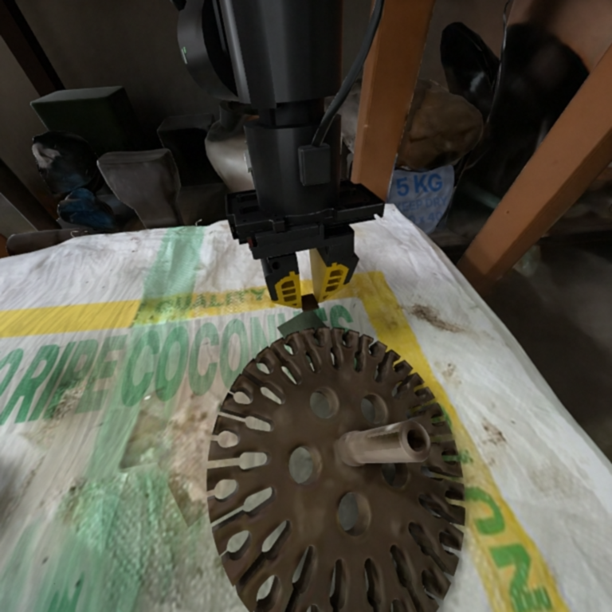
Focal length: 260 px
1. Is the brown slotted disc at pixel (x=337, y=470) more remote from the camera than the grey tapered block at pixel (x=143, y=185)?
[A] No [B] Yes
[A] No
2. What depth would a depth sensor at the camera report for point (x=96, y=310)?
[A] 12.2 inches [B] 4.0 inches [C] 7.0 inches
[A] 12.2 inches
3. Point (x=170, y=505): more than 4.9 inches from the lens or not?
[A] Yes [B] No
[A] Yes
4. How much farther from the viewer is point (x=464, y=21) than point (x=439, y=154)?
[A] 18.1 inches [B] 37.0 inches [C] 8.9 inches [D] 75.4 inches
[C] 8.9 inches
